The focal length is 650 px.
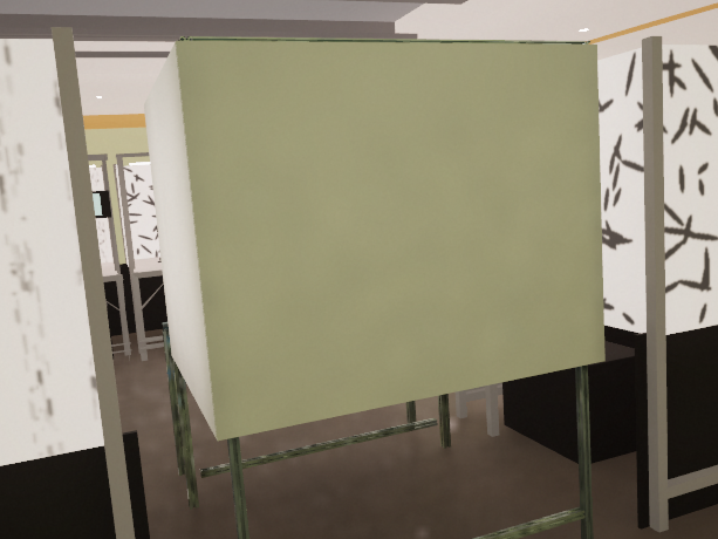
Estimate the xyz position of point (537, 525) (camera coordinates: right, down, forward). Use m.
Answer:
(0.599, 0.861, 2.192)

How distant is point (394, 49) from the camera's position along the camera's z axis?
1800 millimetres

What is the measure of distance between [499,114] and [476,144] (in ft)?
0.399

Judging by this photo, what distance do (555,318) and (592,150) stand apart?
547 millimetres

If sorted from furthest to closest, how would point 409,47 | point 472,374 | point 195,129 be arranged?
point 472,374 > point 409,47 > point 195,129

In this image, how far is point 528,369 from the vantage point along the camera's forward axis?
207.1 cm

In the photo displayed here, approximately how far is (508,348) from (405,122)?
769 mm

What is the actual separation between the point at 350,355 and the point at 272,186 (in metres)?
0.521

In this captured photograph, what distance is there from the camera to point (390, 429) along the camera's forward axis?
313.2 centimetres

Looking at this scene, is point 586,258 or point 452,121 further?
point 586,258

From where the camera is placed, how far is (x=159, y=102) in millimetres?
2039

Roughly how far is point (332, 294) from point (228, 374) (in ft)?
1.152

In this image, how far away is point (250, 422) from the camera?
5.693ft

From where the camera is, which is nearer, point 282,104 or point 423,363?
point 282,104

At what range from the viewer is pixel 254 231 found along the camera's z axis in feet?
5.560

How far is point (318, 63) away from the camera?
172.0cm

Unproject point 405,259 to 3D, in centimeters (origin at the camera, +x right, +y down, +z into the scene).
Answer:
(13.5, -2.9, 187.1)

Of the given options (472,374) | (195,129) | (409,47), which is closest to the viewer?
(195,129)

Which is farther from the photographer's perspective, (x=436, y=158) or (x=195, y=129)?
(x=436, y=158)

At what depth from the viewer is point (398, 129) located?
182.6 cm

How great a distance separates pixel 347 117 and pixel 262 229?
0.383m

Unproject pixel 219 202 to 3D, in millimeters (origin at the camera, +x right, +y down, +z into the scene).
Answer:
(-357, -173, 1653)

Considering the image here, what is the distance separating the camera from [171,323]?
2.534 metres
